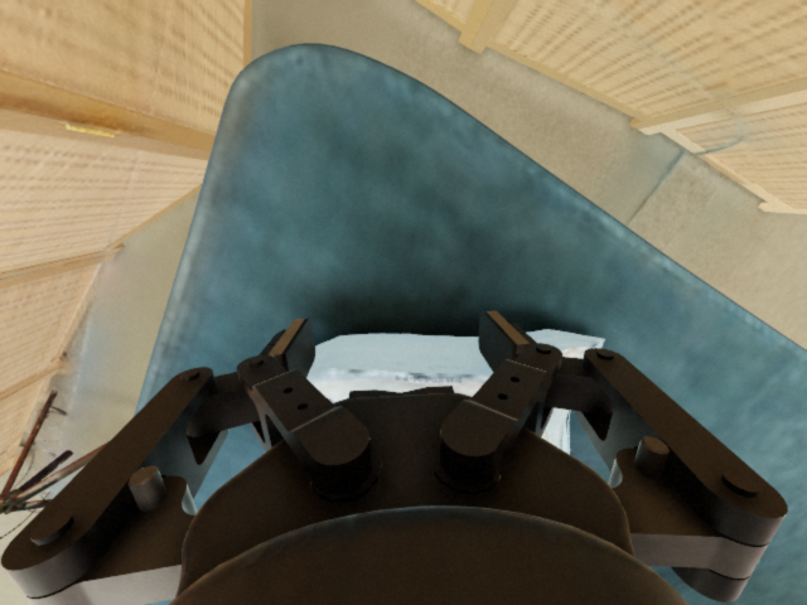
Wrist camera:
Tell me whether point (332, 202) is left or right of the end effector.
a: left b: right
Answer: a: left
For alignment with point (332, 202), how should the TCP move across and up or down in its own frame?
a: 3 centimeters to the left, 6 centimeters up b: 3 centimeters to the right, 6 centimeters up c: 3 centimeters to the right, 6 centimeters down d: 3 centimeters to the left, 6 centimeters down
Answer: a: 3 centimeters to the left, 6 centimeters up
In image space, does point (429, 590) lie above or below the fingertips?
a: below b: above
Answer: a: below
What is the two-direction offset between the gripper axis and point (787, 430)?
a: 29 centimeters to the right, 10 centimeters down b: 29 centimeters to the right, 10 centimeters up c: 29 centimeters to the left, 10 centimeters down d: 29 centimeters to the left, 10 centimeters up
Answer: a: 29 centimeters to the right, 10 centimeters down
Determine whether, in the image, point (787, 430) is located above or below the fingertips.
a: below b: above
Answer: a: below
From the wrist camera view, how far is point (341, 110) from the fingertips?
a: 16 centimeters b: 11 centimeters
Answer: b: 11 centimeters
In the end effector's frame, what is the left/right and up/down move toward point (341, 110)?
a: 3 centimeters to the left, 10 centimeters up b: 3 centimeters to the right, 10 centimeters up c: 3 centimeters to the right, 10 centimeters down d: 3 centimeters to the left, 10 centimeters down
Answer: a: 3 centimeters to the left, 10 centimeters up
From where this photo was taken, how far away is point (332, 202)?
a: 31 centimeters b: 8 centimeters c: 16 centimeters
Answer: c: 16 centimeters
